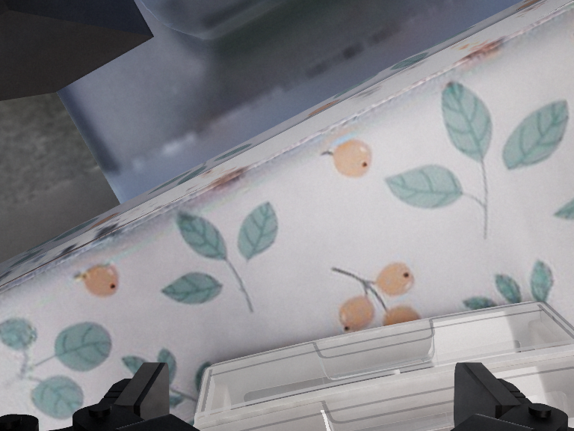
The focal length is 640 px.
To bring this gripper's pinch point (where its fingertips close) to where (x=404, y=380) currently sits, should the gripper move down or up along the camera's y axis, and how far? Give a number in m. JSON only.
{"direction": "down", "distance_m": 0.031}

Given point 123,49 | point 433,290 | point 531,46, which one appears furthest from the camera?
point 123,49

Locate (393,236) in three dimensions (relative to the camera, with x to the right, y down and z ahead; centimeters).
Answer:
(6.3, 1.3, 37.7)

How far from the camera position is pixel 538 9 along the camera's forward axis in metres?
0.374

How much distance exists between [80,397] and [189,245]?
12.1 cm

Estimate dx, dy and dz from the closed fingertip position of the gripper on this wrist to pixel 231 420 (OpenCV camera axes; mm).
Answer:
(-36, 52, 130)

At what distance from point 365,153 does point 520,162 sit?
0.089 m

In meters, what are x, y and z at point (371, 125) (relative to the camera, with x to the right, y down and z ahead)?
(0.048, -0.051, 0.360)

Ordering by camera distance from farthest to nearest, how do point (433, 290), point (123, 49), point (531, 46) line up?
1. point (123, 49)
2. point (433, 290)
3. point (531, 46)

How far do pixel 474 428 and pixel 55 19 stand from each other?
390mm

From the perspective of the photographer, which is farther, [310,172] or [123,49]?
[123,49]

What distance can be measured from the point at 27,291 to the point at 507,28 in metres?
0.319

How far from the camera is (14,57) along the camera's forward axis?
470mm

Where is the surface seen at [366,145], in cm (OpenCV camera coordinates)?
(4.5, -4.0, 36.3)

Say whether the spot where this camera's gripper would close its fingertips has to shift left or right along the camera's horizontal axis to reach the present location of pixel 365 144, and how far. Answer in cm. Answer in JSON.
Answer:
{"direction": "right", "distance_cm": 3.7}

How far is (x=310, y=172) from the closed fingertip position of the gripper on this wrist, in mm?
185

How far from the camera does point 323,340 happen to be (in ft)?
1.273

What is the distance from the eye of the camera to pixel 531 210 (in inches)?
14.78

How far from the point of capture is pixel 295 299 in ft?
1.263

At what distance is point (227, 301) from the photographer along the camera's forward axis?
0.384 metres

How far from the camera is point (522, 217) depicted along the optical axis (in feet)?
1.234

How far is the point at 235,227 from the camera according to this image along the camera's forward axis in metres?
0.373

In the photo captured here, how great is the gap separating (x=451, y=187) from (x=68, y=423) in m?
0.275

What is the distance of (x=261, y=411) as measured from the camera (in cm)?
32.8

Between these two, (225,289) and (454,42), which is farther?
(454,42)

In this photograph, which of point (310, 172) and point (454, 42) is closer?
point (310, 172)
